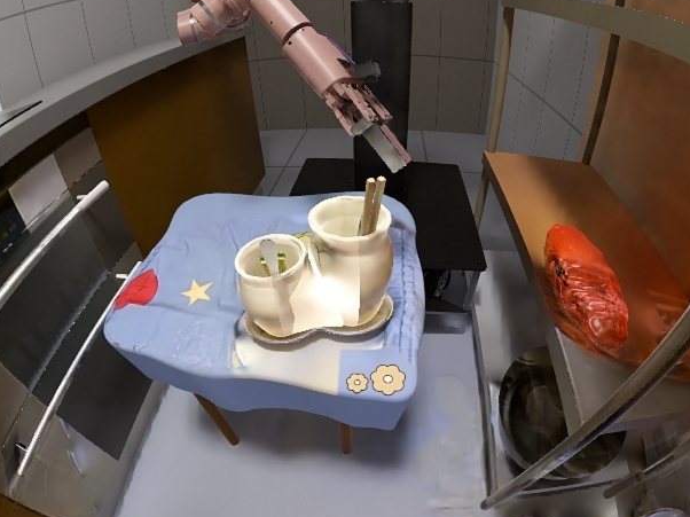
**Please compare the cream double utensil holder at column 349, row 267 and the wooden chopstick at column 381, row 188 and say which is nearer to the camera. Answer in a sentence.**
The wooden chopstick is closest.

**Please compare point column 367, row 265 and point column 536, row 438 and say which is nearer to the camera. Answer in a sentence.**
Point column 367, row 265 is closest.

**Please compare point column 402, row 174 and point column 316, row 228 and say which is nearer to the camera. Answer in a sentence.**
Point column 316, row 228 is closest.

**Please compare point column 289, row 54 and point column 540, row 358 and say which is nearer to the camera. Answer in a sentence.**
Point column 289, row 54 is closest.

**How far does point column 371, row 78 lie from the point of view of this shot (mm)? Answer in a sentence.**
It's about 392 mm away.

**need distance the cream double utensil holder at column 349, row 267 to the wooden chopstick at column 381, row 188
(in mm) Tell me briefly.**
About 97 mm, straight-line.

